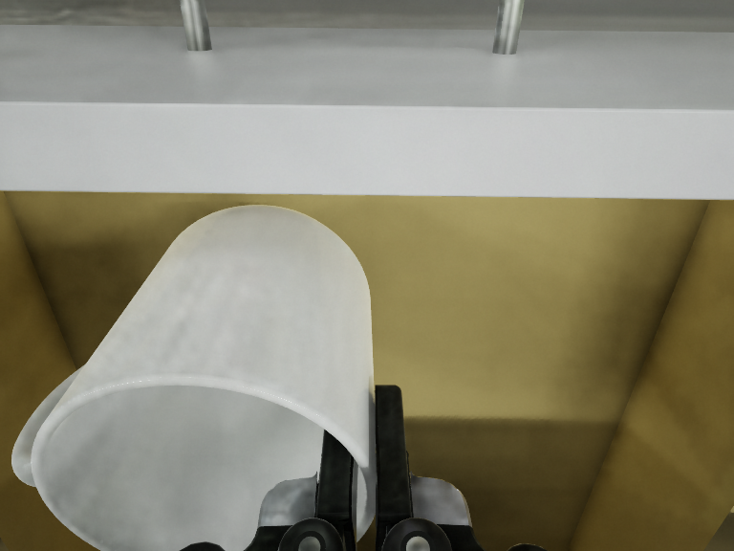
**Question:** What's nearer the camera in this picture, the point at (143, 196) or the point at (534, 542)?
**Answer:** the point at (143, 196)

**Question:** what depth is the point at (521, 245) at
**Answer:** about 226 mm

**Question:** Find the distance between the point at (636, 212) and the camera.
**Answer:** about 217 mm

